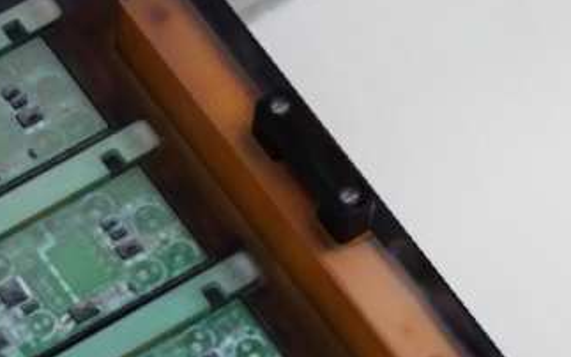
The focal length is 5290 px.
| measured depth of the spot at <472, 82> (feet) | 4.8 |
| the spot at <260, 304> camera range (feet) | 4.3 |
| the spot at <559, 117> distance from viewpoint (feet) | 4.8 |
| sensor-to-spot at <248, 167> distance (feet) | 4.3 |
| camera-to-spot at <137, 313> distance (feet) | 4.3 |
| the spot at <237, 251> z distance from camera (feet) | 4.3 |
